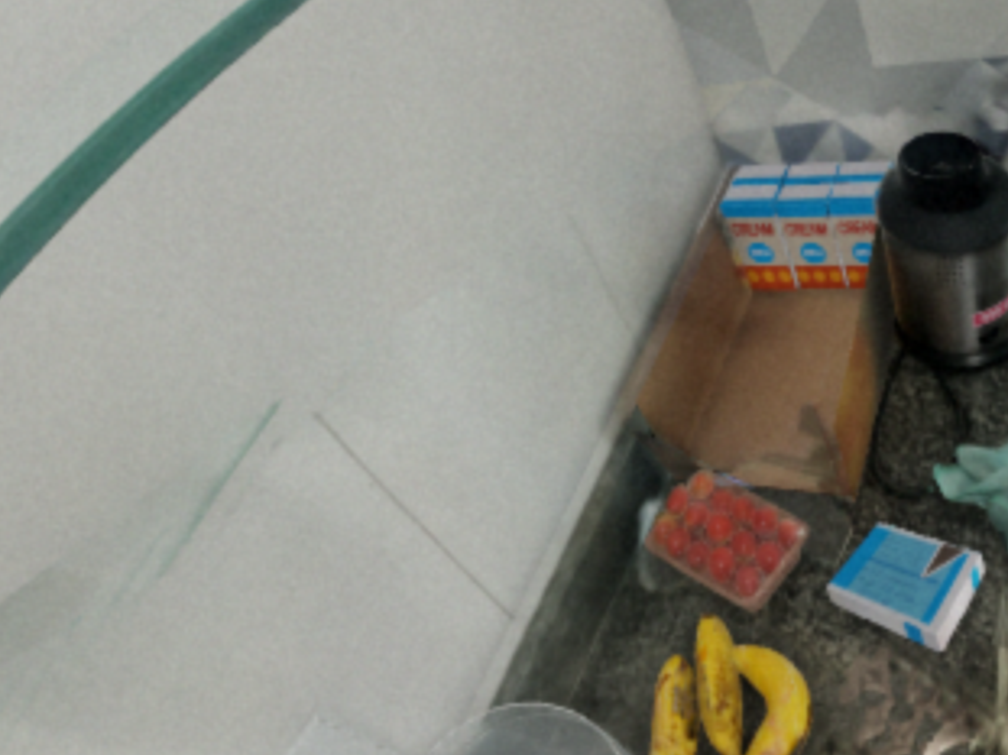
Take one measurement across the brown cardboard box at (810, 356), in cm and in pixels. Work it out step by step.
Actual span ≈ 22.2 cm
Edge pixels: (668, 336), (888, 367)
Apparent span = √((888 − 668)² + (367 − 336)²) = 222 px
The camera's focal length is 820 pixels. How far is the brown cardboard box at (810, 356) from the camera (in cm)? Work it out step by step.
Depth = focal length × actual span / apparent span = 820 × 22.2 / 222 = 82.0 cm
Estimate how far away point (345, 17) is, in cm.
48.4
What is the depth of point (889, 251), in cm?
74.4
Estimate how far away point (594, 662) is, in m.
0.70
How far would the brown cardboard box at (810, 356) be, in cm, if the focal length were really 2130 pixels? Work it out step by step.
Depth = focal length × actual span / apparent span = 2130 × 22.2 / 222 = 213.0 cm
